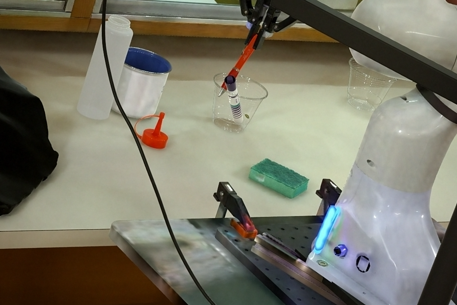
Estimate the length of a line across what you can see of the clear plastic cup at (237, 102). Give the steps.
Actual span ≈ 7.9 cm
Endpoints: (213, 102), (260, 103)
Span in pixels = √((260 - 213)² + (103 - 102)²) = 47 px
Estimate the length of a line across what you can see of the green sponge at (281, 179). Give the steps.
Actual span ≈ 9.3 cm
Endpoints: (253, 165), (305, 191)
Span in pixels = √((305 - 253)² + (191 - 165)²) = 58 px
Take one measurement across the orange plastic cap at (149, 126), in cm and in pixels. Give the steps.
Actual span ≈ 5.2 cm
Endpoints: (148, 115), (153, 147)
Span in pixels = √((153 - 148)² + (147 - 115)²) = 32 px
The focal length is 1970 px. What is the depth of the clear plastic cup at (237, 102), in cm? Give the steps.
Distance = focal length × actual span / span in pixels = 1970 × 7.9 / 47 = 331.1 cm
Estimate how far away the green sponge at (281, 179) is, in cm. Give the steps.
Distance = focal length × actual span / span in pixels = 1970 × 9.3 / 58 = 315.9 cm
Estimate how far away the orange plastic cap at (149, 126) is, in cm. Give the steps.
Distance = focal length × actual span / span in pixels = 1970 × 5.2 / 32 = 320.1 cm
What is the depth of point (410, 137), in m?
2.573
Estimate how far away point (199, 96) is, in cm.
339.3
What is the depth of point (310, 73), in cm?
366.4
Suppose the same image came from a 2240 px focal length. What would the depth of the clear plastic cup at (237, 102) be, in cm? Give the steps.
Distance = focal length × actual span / span in pixels = 2240 × 7.9 / 47 = 376.5 cm
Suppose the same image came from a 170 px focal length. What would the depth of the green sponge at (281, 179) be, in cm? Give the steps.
Distance = focal length × actual span / span in pixels = 170 × 9.3 / 58 = 27.3 cm
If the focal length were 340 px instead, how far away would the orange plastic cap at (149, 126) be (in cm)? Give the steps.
Distance = focal length × actual span / span in pixels = 340 × 5.2 / 32 = 55.2 cm
